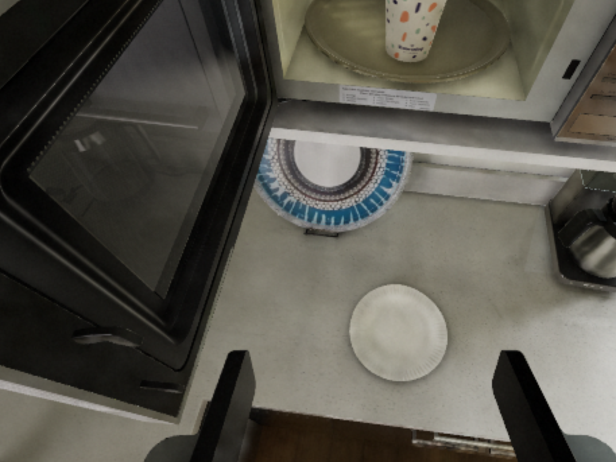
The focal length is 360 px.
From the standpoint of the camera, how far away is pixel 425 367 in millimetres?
775

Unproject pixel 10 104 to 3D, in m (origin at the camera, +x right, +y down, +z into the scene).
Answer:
(-0.106, -0.046, 0.146)

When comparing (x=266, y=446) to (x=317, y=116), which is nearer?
(x=317, y=116)

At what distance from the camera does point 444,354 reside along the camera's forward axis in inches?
31.47

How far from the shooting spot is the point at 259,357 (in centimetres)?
84.2

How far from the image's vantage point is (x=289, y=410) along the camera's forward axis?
776mm

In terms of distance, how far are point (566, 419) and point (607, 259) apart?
37.2cm

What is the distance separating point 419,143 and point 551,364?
2.158ft

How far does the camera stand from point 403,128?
0.478 m

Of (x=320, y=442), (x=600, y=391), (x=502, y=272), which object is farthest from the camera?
(x=320, y=442)

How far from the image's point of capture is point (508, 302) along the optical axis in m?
0.850

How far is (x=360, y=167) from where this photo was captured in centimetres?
91.2

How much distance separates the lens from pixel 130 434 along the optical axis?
0.786 m

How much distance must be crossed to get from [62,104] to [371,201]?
0.817 meters

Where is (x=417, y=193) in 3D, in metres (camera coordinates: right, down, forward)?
(0.336, -0.115, 1.062)

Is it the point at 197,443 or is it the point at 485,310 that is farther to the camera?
the point at 485,310

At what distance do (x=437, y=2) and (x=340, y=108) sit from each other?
176mm

